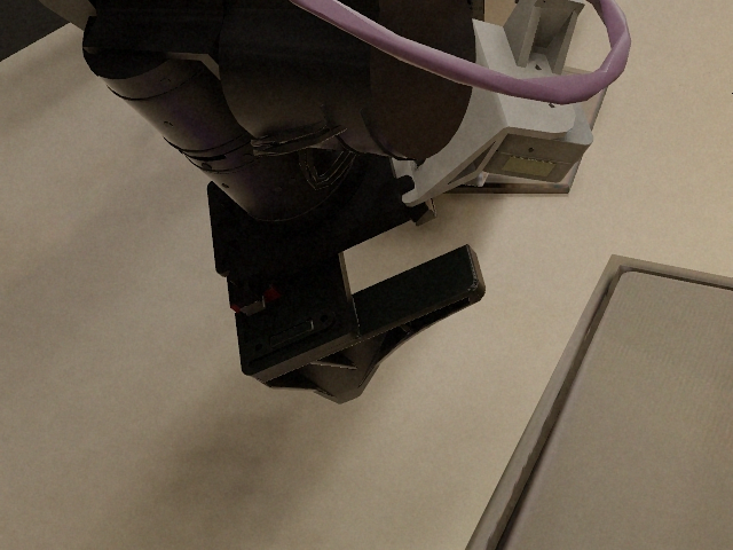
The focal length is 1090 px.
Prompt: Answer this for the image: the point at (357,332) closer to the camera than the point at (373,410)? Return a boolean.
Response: true

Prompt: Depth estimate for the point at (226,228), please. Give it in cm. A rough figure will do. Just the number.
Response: 46

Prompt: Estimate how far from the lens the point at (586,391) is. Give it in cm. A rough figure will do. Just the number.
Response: 59

